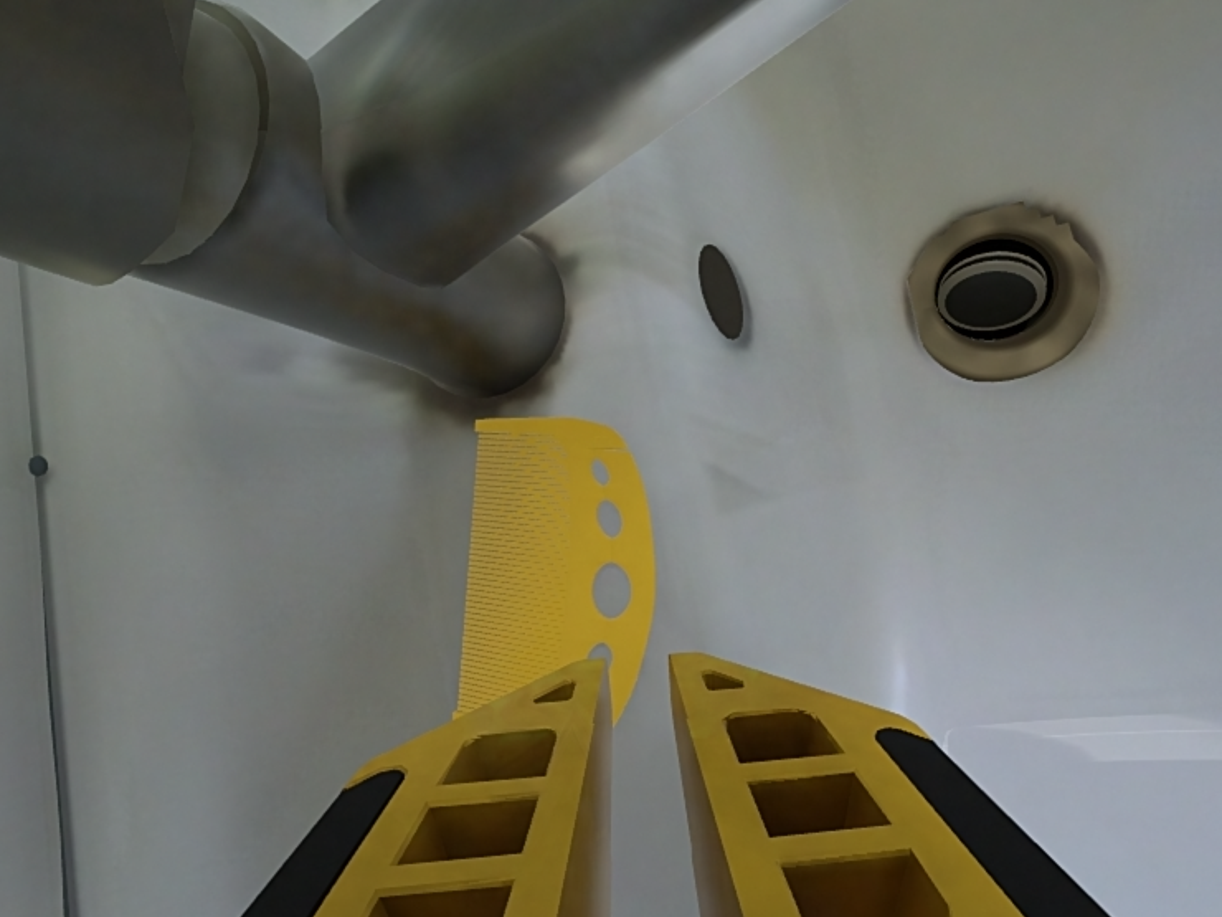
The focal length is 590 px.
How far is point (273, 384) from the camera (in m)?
0.155
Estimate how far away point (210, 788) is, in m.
0.132
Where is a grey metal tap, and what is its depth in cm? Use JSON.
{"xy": [271, 223], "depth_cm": 8.5}
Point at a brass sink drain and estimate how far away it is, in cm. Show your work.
Location: (1008, 359)
Edge pixels: (982, 213), (1029, 374)
Apparent span = √((1029 - 982)² + (374 - 213)²) = 168 px
True span ≈ 6.8 cm
Distance = focal length · true span / apparent span = 590 · 6.8 / 168 = 23.9 cm
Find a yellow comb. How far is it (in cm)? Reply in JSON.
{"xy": [590, 443], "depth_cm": 15.3}
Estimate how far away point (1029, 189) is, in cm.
23.0
